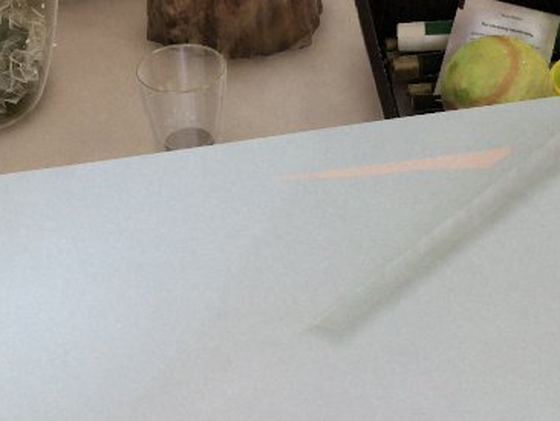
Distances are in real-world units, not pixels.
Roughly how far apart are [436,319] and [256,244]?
101 millimetres

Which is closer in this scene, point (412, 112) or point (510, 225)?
point (510, 225)

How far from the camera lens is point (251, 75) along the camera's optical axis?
1.17 m

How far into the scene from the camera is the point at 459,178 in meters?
0.82

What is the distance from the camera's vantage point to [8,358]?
77.8 centimetres

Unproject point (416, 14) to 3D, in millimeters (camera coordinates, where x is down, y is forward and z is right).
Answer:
(-120, 1159, 84)

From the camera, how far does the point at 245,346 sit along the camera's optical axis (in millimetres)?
757

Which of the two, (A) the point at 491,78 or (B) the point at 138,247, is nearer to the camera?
(B) the point at 138,247

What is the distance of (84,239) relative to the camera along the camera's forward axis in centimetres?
83.6

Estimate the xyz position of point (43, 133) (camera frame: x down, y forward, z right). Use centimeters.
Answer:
(-4.5, 112.8, -14.0)

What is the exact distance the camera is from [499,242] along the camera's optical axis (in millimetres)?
776

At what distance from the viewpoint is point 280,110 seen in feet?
3.71

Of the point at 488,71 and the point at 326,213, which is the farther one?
the point at 488,71

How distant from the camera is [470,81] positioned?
1.05 m

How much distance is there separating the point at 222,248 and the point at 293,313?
0.193 feet

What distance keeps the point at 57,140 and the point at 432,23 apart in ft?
0.77

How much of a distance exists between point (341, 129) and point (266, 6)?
30.7 centimetres
